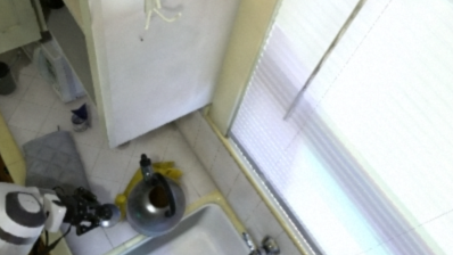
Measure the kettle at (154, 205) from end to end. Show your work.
True size: about 19.9 cm
Edges: (141, 234), (169, 177)
Size in the image = sqrt((169 - 141)^2 + (234 - 177)^2) = 64 px
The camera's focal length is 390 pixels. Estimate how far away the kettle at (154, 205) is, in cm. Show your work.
Distance from the camera = focal length * true size / size in the image = 390 * 19.9 / 64 = 121.3 cm
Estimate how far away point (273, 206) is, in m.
1.12
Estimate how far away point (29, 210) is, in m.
0.83
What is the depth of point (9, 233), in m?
0.81
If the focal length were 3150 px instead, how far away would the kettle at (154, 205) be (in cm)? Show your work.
Distance from the camera = focal length * true size / size in the image = 3150 * 19.9 / 64 = 979.5 cm
